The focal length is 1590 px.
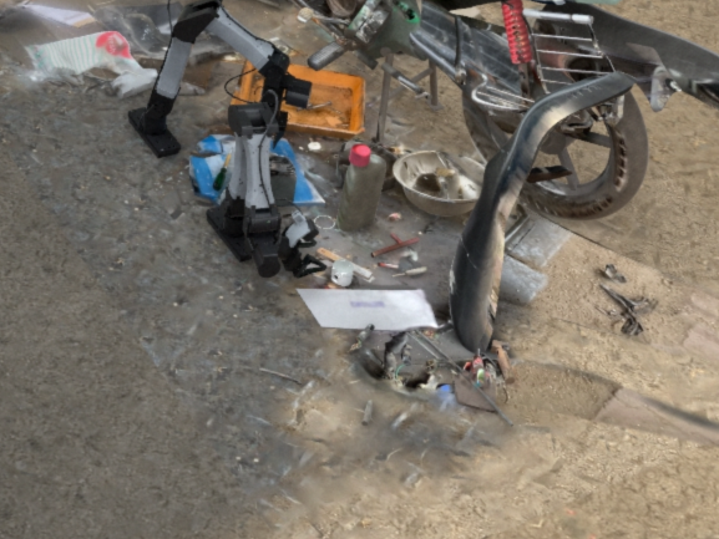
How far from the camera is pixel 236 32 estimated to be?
4.105 m

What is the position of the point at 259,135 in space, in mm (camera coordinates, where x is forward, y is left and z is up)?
(3788, 237, 320)

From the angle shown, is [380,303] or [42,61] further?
[42,61]

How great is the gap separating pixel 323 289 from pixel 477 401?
0.515 m

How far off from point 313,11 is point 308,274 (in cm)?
82.1

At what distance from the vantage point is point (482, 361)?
3888 mm

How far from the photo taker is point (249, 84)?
463.6 centimetres

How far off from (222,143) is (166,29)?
56.7 centimetres

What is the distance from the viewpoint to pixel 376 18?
416.2 cm

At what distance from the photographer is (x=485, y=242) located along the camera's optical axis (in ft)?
12.877

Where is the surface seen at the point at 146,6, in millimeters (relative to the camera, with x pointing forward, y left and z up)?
(4795, 639, 789)

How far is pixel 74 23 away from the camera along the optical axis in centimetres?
473.8

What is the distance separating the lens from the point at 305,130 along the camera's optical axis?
449.4cm

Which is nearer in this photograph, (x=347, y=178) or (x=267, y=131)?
(x=267, y=131)

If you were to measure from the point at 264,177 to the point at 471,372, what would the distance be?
68.9 cm

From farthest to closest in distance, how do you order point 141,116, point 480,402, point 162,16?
point 162,16 > point 141,116 > point 480,402

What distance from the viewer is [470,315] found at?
12.921 feet
